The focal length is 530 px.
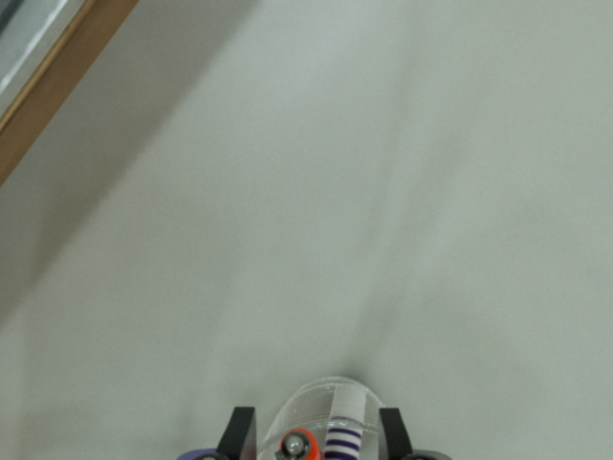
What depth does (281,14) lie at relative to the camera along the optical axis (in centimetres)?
24.3

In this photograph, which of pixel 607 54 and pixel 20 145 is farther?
pixel 607 54

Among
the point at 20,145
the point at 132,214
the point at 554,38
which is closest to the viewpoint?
the point at 20,145

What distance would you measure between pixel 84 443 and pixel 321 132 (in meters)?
0.216

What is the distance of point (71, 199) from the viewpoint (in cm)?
26.7

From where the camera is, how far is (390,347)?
0.918 ft

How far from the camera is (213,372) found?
28.7 cm

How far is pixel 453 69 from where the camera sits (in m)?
0.246

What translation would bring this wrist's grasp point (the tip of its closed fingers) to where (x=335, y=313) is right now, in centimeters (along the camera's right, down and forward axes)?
(1.1, -2.9, 8.9)

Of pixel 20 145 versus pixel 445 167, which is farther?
pixel 445 167

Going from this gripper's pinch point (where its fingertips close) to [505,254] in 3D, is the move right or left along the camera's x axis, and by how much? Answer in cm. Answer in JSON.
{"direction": "right", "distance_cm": 9.7}

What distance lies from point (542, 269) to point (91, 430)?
25.9 centimetres

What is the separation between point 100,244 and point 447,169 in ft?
0.585

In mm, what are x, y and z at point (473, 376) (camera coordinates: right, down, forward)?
(90, 79, 282)

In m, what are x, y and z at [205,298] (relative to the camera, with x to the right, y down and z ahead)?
(-0.052, 0.036, 0.277)

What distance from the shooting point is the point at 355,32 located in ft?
0.799

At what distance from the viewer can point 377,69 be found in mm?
247

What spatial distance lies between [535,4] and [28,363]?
1.026 feet

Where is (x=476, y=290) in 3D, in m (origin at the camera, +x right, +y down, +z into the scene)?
(0.088, 0.031, 0.270)

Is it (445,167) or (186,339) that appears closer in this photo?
(445,167)

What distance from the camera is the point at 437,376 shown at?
0.283m

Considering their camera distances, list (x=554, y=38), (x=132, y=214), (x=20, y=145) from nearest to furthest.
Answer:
(x=20, y=145) < (x=554, y=38) < (x=132, y=214)

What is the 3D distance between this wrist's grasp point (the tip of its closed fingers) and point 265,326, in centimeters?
9.8

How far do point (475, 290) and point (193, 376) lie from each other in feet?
0.515

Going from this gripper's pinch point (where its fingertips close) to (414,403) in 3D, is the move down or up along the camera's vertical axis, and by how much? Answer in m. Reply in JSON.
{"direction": "down", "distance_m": 0.022}

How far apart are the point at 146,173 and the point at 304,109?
8.3 centimetres

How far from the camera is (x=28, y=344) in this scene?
287 millimetres
